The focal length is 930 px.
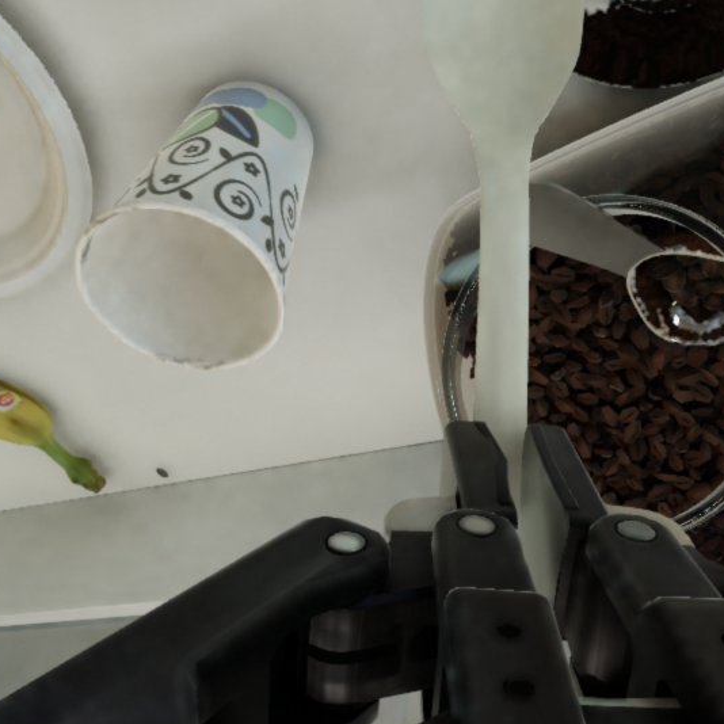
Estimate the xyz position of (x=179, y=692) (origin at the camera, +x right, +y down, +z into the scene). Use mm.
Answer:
(-18, 32, 90)

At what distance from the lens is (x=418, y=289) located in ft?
1.660

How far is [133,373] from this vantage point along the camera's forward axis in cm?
60.3

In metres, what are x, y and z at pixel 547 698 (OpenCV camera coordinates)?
(0.017, 0.031, 0.086)

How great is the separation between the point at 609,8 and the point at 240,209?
161 mm

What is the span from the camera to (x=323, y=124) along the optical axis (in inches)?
17.40

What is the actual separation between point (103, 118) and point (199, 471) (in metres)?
0.288

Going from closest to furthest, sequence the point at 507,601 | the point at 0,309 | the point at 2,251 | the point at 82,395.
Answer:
the point at 507,601
the point at 2,251
the point at 0,309
the point at 82,395

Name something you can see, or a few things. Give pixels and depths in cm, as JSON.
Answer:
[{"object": "cream spoon", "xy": [483, 6], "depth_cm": 19.9}, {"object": "paper cup", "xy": [204, 217], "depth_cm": 34.5}, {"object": "yellow banana", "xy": [6, 408], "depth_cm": 62.0}]

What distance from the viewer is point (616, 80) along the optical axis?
0.380 metres

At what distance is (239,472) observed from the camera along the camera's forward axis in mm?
661

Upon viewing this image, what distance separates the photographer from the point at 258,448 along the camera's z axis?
2.088 ft

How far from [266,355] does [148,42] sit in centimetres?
20.4

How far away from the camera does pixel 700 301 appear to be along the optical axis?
0.362 meters

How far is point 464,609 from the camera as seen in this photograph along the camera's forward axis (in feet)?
0.327

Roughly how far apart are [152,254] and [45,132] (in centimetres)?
9.4

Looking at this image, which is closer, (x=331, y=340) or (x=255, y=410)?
(x=331, y=340)

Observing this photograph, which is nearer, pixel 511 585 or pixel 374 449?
pixel 511 585
